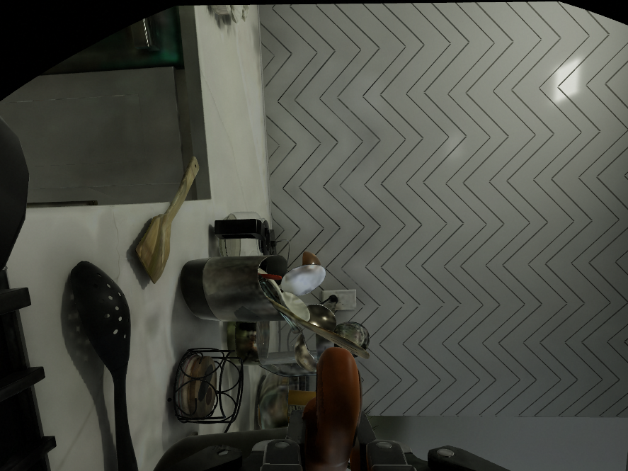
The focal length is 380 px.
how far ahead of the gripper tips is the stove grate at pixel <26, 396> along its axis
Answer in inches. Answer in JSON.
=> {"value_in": 4.8}
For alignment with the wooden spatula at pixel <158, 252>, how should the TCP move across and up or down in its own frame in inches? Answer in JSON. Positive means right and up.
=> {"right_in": -8.5, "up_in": 4.4}
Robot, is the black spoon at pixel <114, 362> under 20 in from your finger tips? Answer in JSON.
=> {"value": true}
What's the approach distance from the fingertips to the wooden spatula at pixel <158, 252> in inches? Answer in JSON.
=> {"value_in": 13.7}
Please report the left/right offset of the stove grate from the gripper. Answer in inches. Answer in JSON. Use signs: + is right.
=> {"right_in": -8.8}
